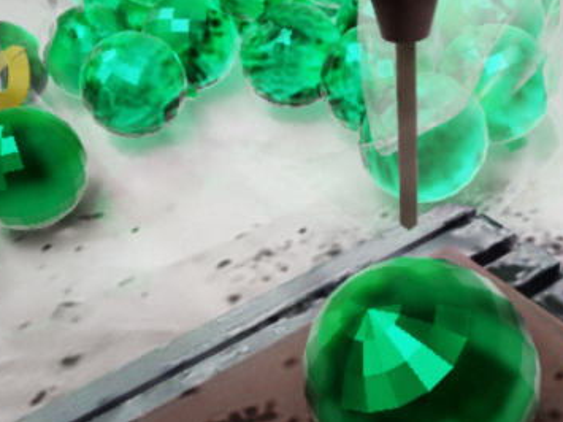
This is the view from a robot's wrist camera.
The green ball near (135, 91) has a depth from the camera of 34.8 cm.
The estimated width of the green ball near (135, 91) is 5.0 cm.
